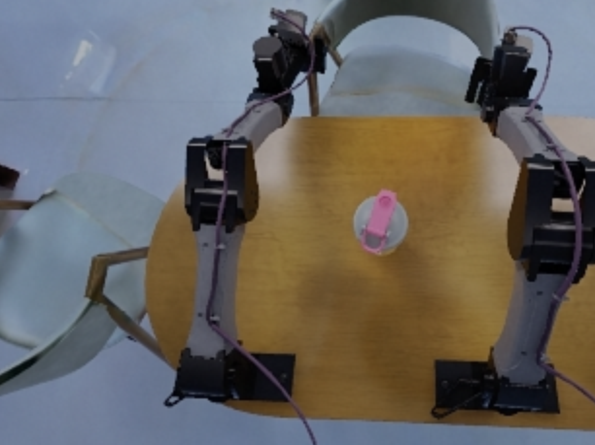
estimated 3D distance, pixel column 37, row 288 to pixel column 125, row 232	0.227 meters
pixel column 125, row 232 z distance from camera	1.097 meters
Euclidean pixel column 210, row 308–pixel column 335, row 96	0.703 meters
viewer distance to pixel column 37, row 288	1.113 meters
